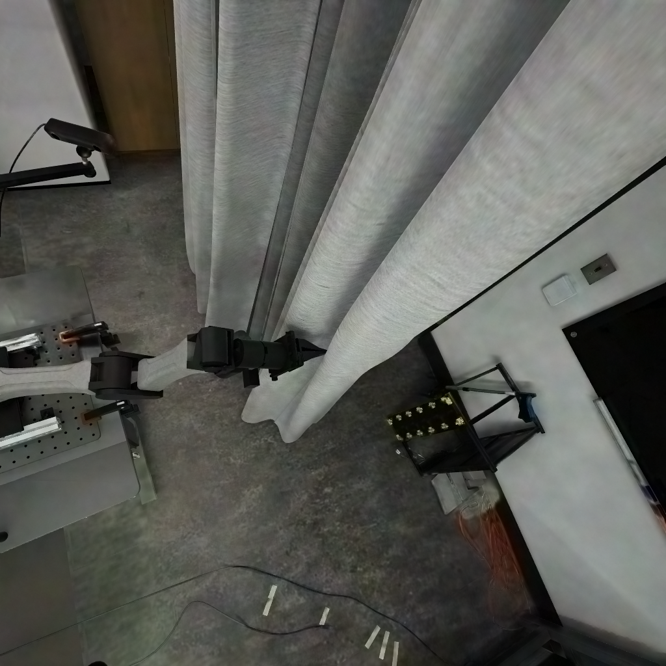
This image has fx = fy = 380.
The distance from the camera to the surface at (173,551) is 5 feet.
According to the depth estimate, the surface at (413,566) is 6 feet from the camera.
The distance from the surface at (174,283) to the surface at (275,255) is 3 feet.
